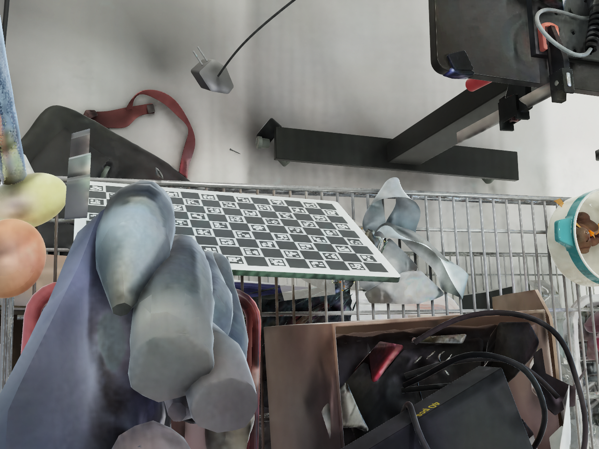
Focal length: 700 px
Q1. What is the distance between the camera and the spot at (x=451, y=25) in inches? Use a full sentence.
A1. The estimated depth of the spot at (x=451, y=25) from the camera is 35.6 in.

Q2. Please tell me the depth of the twisted blue-gray strips at (x=374, y=228) as seen from the camera. (in inches) Use a full sentence.
A2. Along the camera's viewing axis, the twisted blue-gray strips at (x=374, y=228) are 33.6 in out.

Q3. What's the length of the vector from the twisted blue-gray strips at (x=374, y=228) to the spot at (x=478, y=331) in inches? Use a full sentence.
A3. distance from the twisted blue-gray strips at (x=374, y=228) to the spot at (x=478, y=331) is roughly 7.8 in

Q4. Which one is closer up, the spot at (x=147, y=280) or the spot at (x=490, y=417)? Use a full sentence.
A4. Of the two, the spot at (x=147, y=280) and the spot at (x=490, y=417), the one nearest the camera is the spot at (x=147, y=280).

Q5. Which is at a greater distance from the camera, the spot at (x=418, y=300) or the spot at (x=478, y=331)? Use a full sentence.
A5. Looking at the spot at (x=418, y=300) and the spot at (x=478, y=331), the one further back is the spot at (x=418, y=300).

Q6. Report the depth value at the spot at (x=304, y=133). (in inches) Tell me briefly.
A6. The depth at the spot at (x=304, y=133) is 61.2 in.

